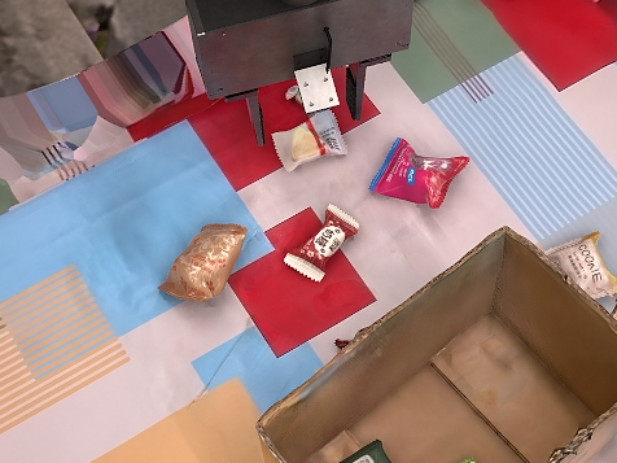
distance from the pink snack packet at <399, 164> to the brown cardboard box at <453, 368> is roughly 0.19 metres
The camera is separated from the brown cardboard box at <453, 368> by 0.94 metres.
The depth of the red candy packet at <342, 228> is 1.00 metres.
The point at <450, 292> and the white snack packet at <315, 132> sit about 0.25 metres from each other.
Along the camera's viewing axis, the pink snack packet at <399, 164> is 1.02 metres out.
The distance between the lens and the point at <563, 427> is 0.92 metres.
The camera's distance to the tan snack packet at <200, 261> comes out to 0.97 metres.
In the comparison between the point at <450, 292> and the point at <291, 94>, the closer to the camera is the point at <450, 292>.
